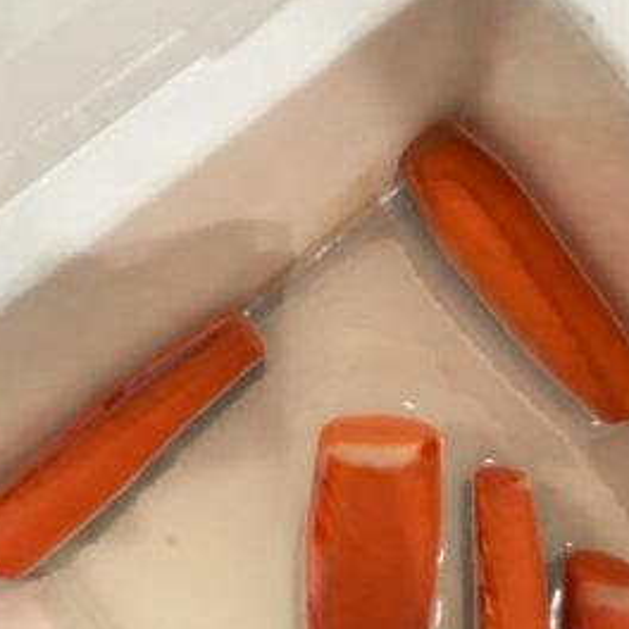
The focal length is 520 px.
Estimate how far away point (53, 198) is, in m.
0.118
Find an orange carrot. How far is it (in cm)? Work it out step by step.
Pixel: (544, 277)
Opposite edges: (412, 142), (610, 423)
Size in pixels = √((610 − 412)² + (423 − 142)²) = 344 px
Physical size ≈ 11.7 cm
Depth = focal length × physical size / size in pixels = 520 × 11.7 / 344 = 17.7 cm
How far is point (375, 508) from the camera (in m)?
0.108
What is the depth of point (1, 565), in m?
0.175
